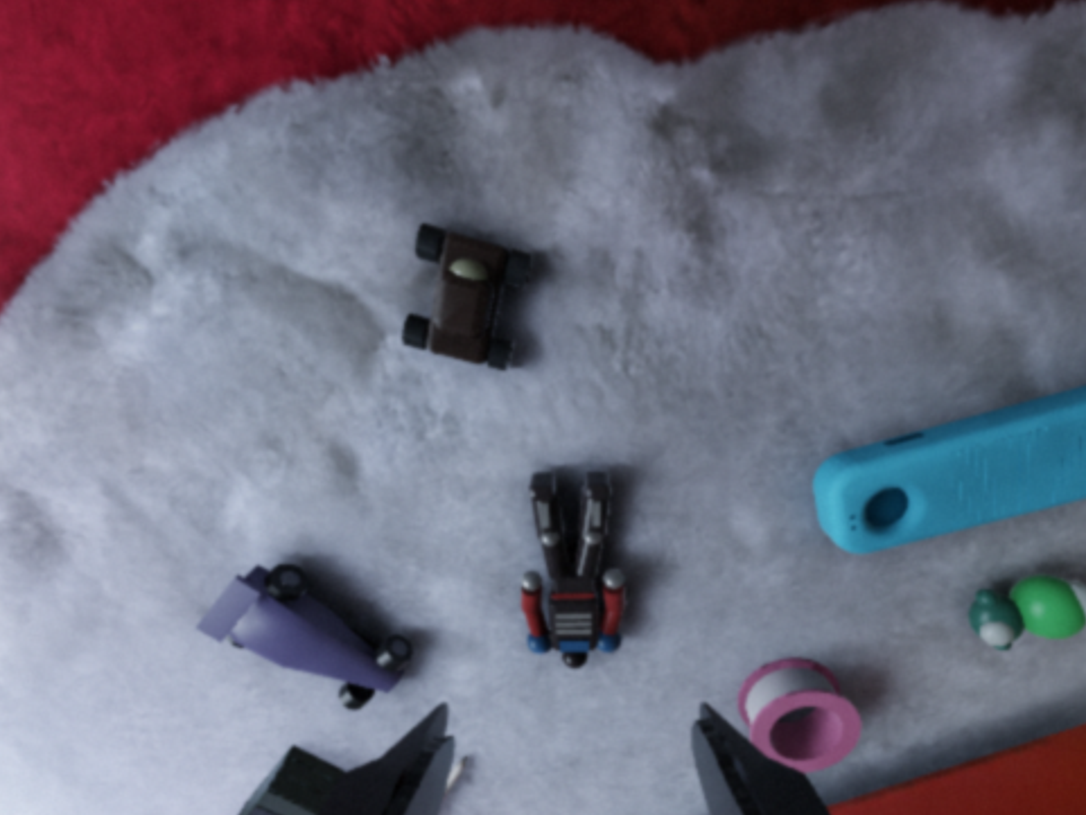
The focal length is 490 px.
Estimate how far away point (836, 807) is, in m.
0.203
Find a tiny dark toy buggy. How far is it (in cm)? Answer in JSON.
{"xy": [468, 328], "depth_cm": 14.1}
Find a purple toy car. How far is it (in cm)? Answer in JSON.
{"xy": [301, 640], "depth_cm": 17.5}
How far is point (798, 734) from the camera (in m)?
0.203
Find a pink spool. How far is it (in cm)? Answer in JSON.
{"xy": [795, 680], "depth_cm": 19.1}
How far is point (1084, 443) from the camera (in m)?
0.152
